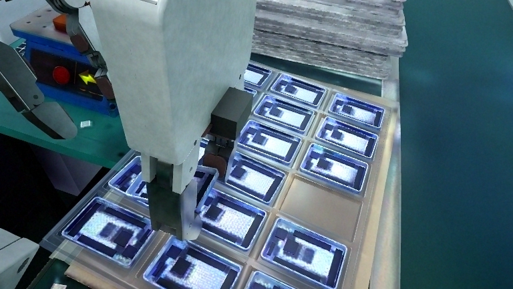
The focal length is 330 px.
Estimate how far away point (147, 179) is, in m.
0.268
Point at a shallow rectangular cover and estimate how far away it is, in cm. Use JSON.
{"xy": [107, 229], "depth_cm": 42.3}
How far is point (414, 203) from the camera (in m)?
0.529
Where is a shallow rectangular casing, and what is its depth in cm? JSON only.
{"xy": [286, 240], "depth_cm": 43.9}
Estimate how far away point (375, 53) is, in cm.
71.3
